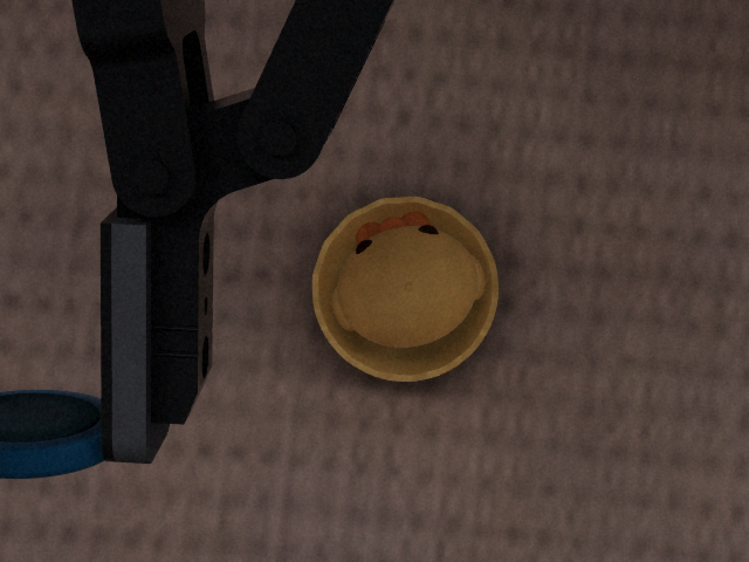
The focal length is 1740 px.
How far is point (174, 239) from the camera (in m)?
0.253
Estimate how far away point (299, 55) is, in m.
0.240
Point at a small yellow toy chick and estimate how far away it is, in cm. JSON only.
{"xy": [410, 260], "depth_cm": 41.7}
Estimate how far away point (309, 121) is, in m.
0.242
